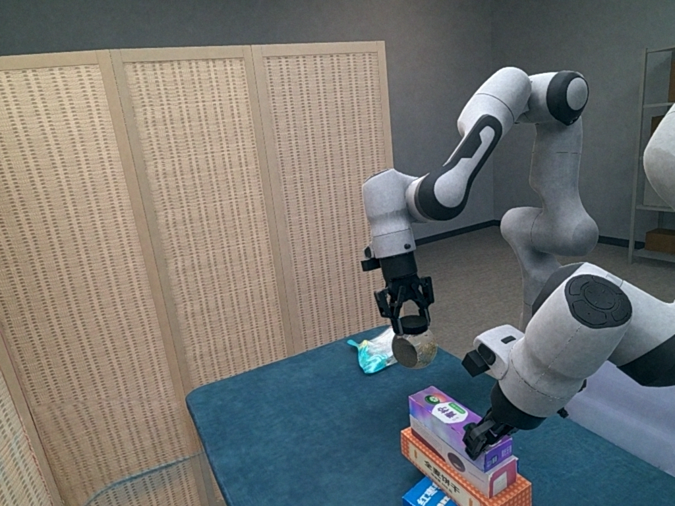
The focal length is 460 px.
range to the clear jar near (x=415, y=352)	949 mm
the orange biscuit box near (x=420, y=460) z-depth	819 mm
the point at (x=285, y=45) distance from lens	1561 mm
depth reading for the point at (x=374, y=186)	939 mm
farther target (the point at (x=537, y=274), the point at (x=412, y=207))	the point at (x=537, y=274)
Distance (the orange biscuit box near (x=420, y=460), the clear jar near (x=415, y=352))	210 mm
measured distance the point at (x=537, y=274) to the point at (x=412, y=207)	451 mm
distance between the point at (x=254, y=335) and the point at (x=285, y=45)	1038 mm
